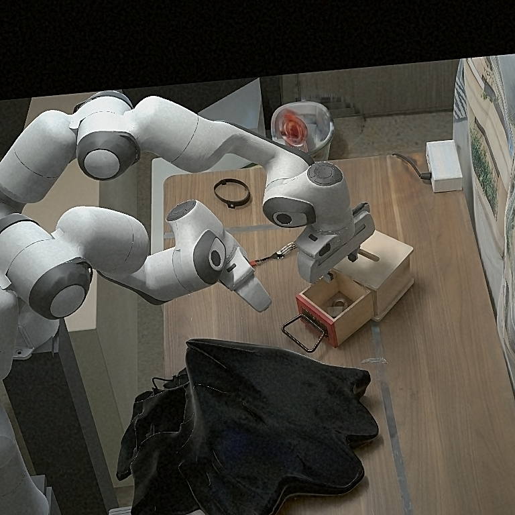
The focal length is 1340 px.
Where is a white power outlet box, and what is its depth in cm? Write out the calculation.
Position in the image: (444, 161)
Edge pixels: (429, 169), (459, 162)
Span in the image = √((459 - 429)² + (169 - 162)²) = 31 px
Real span ≈ 7.6 cm
Distance from the camera = focal length · real span / span in the image = 1340 · 7.6 / 31 = 328.5 cm
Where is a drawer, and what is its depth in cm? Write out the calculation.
Position in the image: (316, 316)
Edge pixels: (293, 341), (361, 283)
Span in the image = √((361 - 293)² + (341 - 283)²) = 89 px
Real span ≈ 19.5 cm
Distance from the camera = focal length · real span / span in the image = 1340 · 19.5 / 89 = 293.6 cm
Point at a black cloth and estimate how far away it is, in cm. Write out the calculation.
Position in the image: (275, 448)
Edge pixels: (128, 426), (378, 426)
Span in the image = 378 - 128 = 250 px
Real span ≈ 53.4 cm
Distance from the camera = focal length · real span / span in the image = 1340 · 53.4 / 250 = 286.2 cm
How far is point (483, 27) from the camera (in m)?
1.120
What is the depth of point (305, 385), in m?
2.736
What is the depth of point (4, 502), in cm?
254.3
